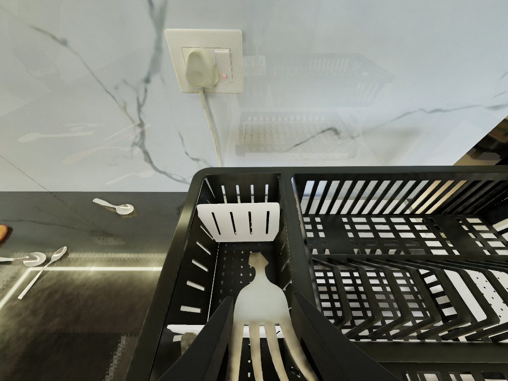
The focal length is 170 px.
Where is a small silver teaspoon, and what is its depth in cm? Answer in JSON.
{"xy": [53, 258], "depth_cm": 41.9}
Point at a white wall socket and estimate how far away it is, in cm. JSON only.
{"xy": [196, 45], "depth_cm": 27.8}
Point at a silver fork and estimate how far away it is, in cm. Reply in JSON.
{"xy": [264, 299], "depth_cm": 9.2}
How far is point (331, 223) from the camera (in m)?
0.272
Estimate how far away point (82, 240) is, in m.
0.453
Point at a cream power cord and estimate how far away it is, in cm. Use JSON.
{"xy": [202, 98], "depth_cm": 32.2}
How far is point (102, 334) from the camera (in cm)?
32.8
